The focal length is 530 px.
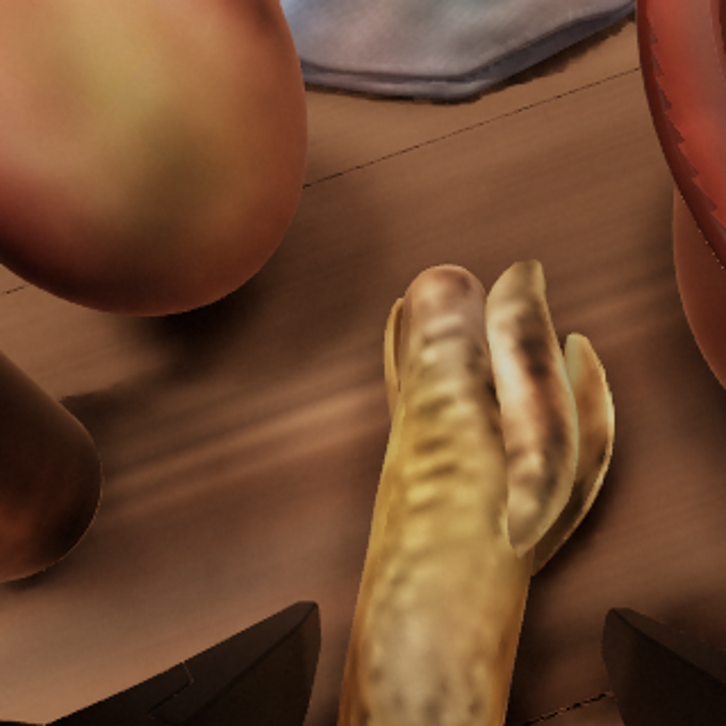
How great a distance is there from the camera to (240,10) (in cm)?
11.8

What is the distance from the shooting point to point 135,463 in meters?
0.140

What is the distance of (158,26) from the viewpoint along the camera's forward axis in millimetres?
108

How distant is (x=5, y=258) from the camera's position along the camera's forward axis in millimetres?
121

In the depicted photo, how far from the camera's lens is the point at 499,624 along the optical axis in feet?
0.267

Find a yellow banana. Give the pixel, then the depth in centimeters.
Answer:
(424, 699), 7.3 centimeters

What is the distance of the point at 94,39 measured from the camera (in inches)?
4.12

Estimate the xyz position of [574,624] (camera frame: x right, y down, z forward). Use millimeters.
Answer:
(50, 62, 103)

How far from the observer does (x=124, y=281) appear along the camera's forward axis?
4.77 inches

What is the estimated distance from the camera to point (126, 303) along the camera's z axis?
0.128 metres
